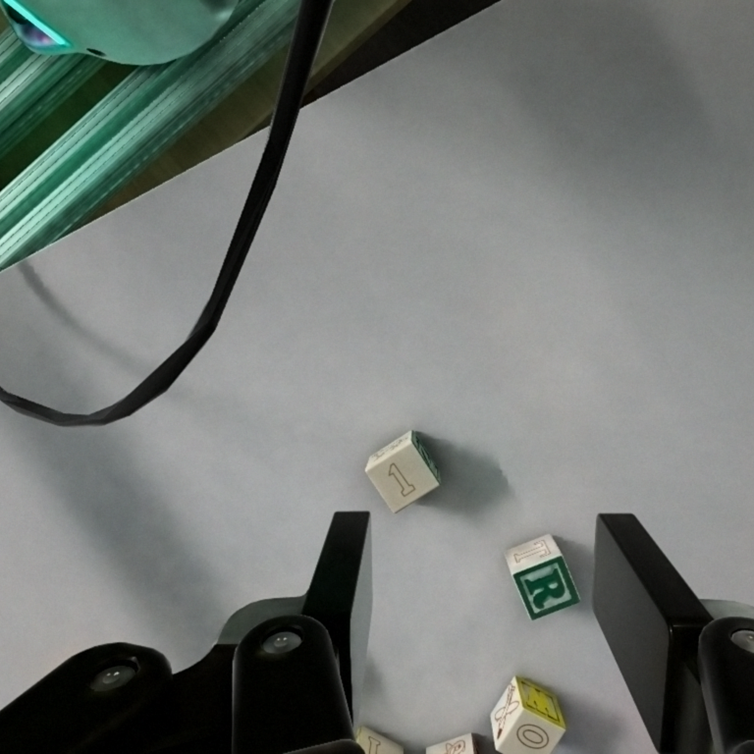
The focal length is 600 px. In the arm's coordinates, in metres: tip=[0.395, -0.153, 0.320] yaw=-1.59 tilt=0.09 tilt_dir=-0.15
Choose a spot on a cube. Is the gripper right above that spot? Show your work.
Cube: pixel (398, 467)
Where the gripper would land: (441, 392)
Offset right in the image ~ -0.024 m
Offset up in the image ~ -0.036 m
Image right, in the arm's axes = (cos(yaw), sin(yaw)) = (cos(-1.59), sin(-1.59)) = (-0.019, -1.000)
Image up, in the arm's axes = (-sin(yaw), cos(yaw)) = (1.000, -0.019)
Move = offset right * image right + offset up * image up = -0.024 * (-0.019, -1.000) + (-0.036) * (1.000, -0.019) = (-0.036, 0.025) m
Target = tip + move = (0.395, -0.153) + (-0.036, 0.025) = (0.359, -0.128) m
Length of the move = sqrt((-0.036)**2 + 0.025**2) = 0.044 m
Lined up (within 0.02 m)? 0.044 >= 0.02, so no
